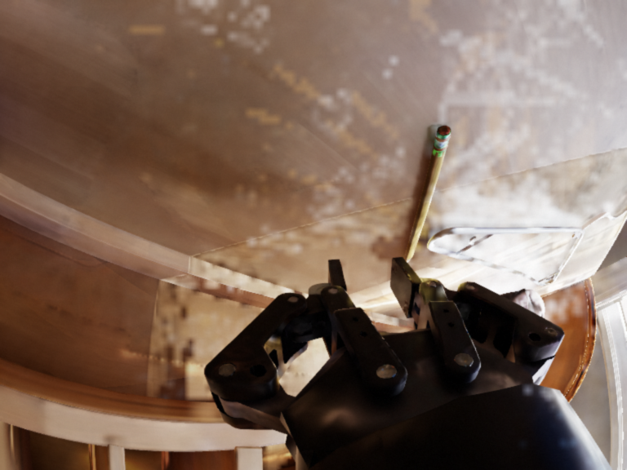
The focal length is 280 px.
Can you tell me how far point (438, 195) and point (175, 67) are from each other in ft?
0.61

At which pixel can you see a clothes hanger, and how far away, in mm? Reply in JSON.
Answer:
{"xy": [580, 230], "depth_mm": 238}

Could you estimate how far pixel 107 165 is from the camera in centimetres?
14.7

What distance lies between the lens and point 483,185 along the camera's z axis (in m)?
0.18

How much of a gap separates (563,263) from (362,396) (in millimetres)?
485

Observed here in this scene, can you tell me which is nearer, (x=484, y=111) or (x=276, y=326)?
(x=276, y=326)

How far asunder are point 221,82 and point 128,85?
5.0 cm

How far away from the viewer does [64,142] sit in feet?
0.40

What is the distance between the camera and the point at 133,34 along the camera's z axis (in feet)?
0.27

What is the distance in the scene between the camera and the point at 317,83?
0.12m

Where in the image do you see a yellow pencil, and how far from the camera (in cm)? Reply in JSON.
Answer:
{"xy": [429, 184], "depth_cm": 17.2}

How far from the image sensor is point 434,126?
139 millimetres

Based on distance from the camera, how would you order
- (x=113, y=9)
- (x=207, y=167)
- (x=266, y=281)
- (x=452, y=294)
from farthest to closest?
1. (x=266, y=281)
2. (x=207, y=167)
3. (x=452, y=294)
4. (x=113, y=9)

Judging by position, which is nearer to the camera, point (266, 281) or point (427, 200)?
point (427, 200)

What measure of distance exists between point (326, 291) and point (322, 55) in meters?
0.10

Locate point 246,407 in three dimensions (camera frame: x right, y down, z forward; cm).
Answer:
(-2.1, 5.4, 7.4)

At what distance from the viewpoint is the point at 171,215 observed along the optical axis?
199 millimetres

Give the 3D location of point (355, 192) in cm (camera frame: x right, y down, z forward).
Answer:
(2.9, -2.9, 18.8)

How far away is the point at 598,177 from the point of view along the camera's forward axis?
0.540ft
